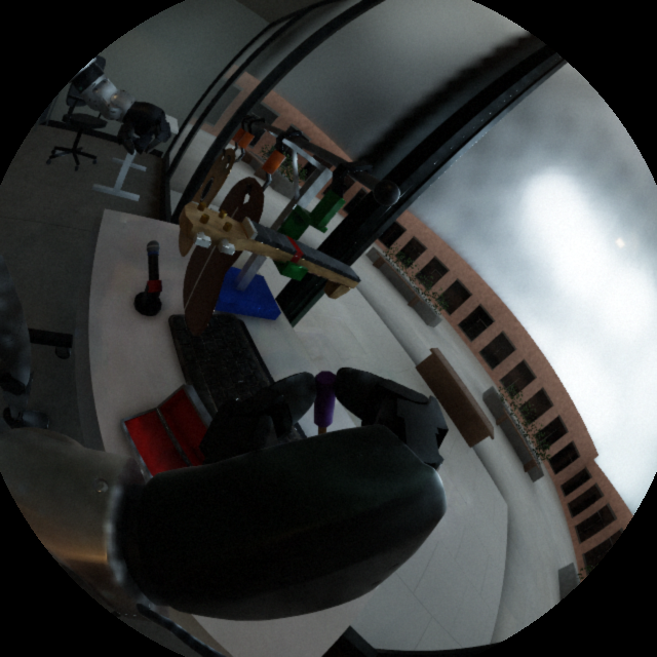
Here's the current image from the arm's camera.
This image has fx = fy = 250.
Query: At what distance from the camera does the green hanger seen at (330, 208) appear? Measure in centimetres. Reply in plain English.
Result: The range from the camera to the green hanger seen at (330, 208) is 14.0 centimetres.
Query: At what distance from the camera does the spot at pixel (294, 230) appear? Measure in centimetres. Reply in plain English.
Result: The range from the camera to the spot at pixel (294, 230) is 16.4 centimetres.
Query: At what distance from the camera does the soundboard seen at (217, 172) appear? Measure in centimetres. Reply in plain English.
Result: The range from the camera to the soundboard seen at (217, 172) is 29.5 centimetres.
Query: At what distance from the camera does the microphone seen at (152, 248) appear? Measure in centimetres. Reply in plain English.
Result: The range from the camera to the microphone seen at (152, 248) is 26.2 centimetres.
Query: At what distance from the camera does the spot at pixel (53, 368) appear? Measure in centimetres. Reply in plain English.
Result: The range from the camera to the spot at pixel (53, 368) is 52.3 centimetres.
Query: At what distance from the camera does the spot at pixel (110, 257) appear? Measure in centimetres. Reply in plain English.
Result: The range from the camera to the spot at pixel (110, 257) is 28.2 centimetres.
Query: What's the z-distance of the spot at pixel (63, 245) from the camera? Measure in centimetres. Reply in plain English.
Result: The spot at pixel (63, 245) is at a depth of 78.3 centimetres.
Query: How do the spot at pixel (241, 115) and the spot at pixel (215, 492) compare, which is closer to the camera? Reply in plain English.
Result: Comparing the spot at pixel (241, 115) with the spot at pixel (215, 492), the nearer to the camera is the spot at pixel (215, 492).
